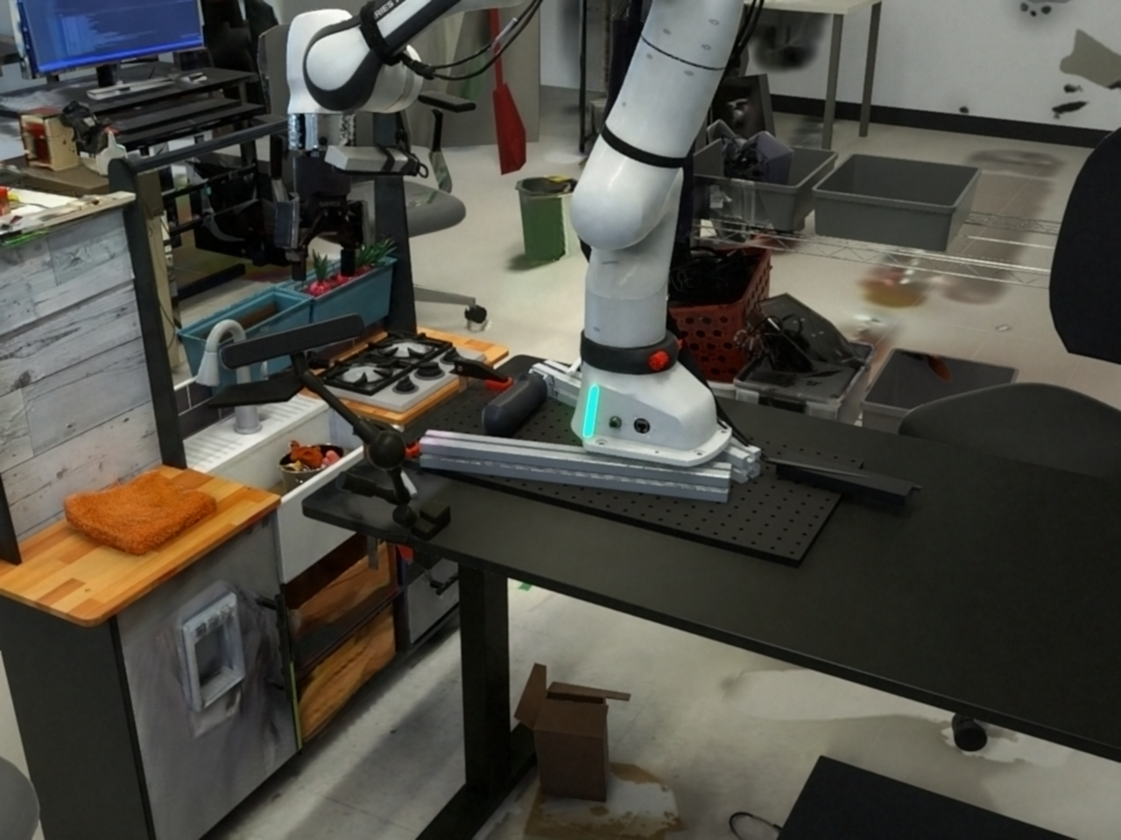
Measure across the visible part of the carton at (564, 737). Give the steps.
Real size ≈ 19.7 cm
Edge pixels: (551, 795), (576, 685)
Size in pixels = √((576 - 551)² + (795 - 685)²) = 113 px
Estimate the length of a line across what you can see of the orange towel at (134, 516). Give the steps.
Real size ≈ 19.0 cm
Edge pixels: (83, 532), (208, 494)
Size in pixels = √((208 - 83)² + (532 - 494)²) = 131 px
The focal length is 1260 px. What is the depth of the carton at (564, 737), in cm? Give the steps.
Distance = focal length × real size / size in pixels = 1260 × 19.7 / 113 = 219.7 cm
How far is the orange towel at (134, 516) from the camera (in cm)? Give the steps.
Distance = focal length × real size / size in pixels = 1260 × 19.0 / 131 = 182.7 cm
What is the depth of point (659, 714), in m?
2.43
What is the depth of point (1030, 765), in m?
2.30
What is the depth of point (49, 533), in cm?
191.6
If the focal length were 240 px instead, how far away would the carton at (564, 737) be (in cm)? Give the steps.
Distance = focal length × real size / size in pixels = 240 × 19.7 / 113 = 41.8 cm
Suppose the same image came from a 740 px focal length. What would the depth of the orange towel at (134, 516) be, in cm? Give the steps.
Distance = focal length × real size / size in pixels = 740 × 19.0 / 131 = 107.3 cm
